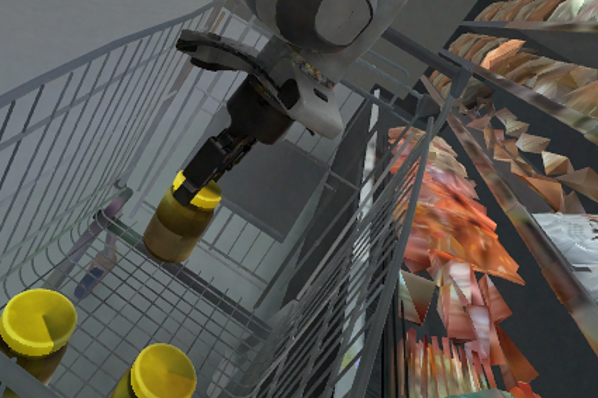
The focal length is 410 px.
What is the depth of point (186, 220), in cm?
49.6
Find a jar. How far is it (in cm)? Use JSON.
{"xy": [165, 244], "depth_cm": 50.9}
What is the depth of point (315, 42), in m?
0.346
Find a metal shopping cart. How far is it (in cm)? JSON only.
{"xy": [283, 175], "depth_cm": 69.9}
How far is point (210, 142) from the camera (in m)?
0.423
